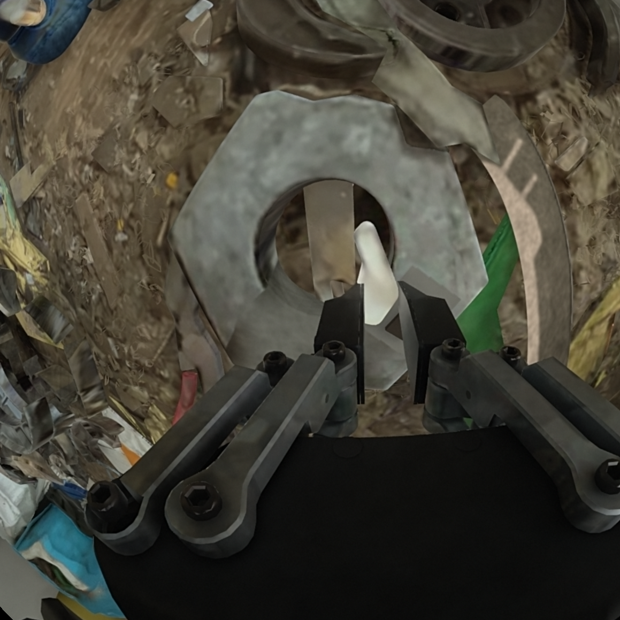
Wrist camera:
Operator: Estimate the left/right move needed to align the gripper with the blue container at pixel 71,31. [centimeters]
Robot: left by 26.3 cm
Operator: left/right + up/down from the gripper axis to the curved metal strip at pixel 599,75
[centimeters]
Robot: right by 14.8 cm, up by 12.7 cm
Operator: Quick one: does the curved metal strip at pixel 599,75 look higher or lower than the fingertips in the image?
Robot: higher
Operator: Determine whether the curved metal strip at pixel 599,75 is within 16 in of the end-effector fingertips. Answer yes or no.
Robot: yes
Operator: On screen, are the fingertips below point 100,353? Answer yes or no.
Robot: no
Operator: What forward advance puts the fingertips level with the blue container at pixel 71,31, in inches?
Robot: about 3.3 in
